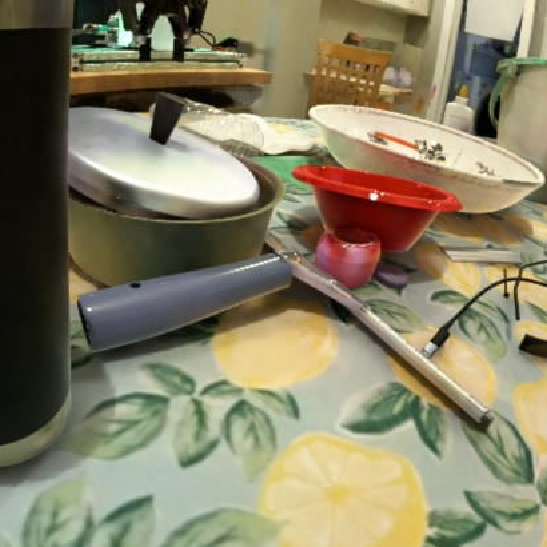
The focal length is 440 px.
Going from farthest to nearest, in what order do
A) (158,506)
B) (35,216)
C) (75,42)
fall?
(75,42), (158,506), (35,216)

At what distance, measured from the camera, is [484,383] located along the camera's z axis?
0.805ft

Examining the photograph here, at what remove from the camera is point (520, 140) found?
2.074 ft

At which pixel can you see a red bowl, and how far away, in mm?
(383, 211), 314 mm

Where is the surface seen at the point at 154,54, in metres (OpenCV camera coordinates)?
(-0.235, -0.454, 0.795)

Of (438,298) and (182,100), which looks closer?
(182,100)

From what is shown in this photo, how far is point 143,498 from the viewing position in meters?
0.15

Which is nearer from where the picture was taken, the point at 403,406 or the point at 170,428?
the point at 170,428

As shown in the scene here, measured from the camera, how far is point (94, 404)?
182 millimetres

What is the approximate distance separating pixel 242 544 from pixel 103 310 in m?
0.12

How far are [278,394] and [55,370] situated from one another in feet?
0.37

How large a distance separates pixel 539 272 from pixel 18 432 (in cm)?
46.3

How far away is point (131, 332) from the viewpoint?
0.20m

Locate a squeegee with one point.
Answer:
(168, 303)

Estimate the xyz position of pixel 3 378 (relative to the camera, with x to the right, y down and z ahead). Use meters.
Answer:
(-0.082, 0.035, 0.115)

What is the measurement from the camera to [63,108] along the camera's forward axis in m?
0.10

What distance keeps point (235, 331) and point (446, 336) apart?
0.438 feet

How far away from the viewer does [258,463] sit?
0.18m

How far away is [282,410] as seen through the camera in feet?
0.68
